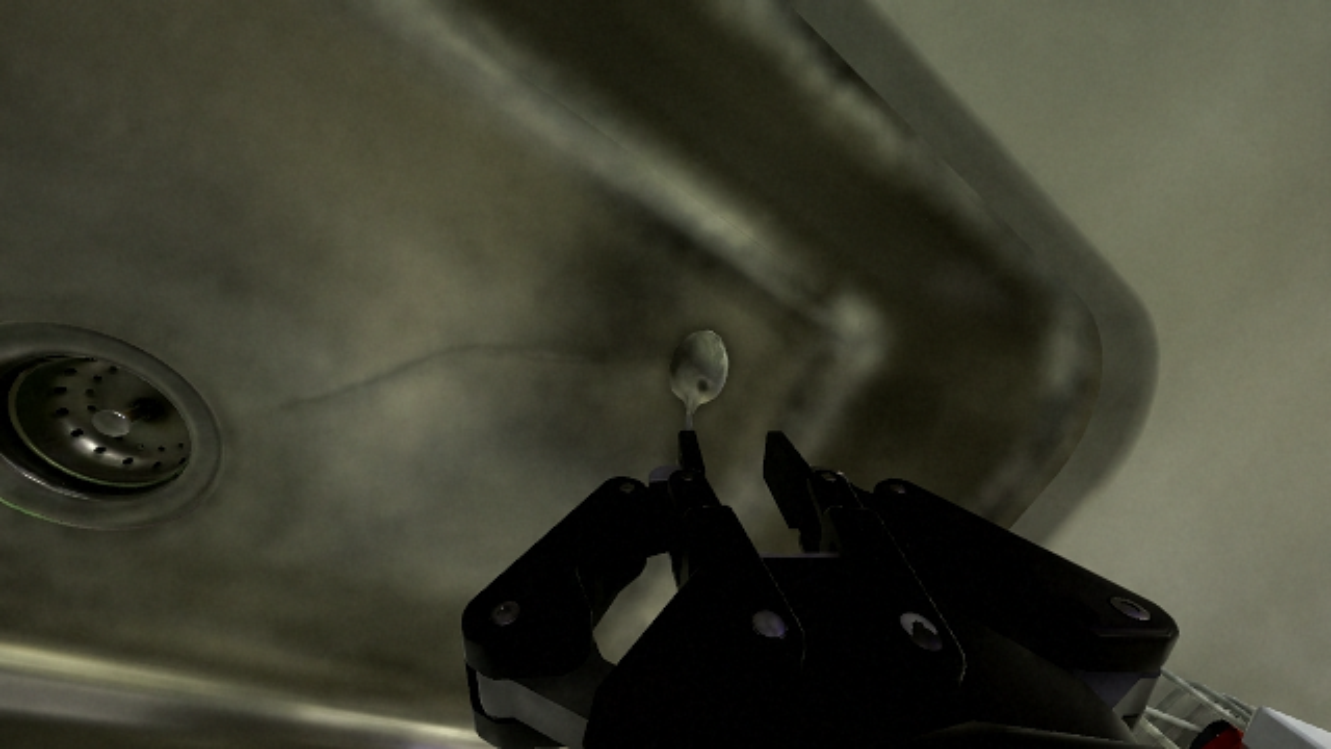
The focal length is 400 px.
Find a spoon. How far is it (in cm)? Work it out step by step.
Position in the image: (706, 367)
Endpoints: (669, 379), (725, 379)
Apparent span = 725 − 669 = 56 px
Actual span ≈ 3.5 cm
Depth = focal length × actual span / apparent span = 400 × 3.5 / 56 = 25.0 cm
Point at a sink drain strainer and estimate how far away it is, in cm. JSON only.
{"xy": [50, 440], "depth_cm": 22.0}
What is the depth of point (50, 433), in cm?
22.1
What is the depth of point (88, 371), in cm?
22.3
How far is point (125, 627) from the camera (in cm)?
23.1
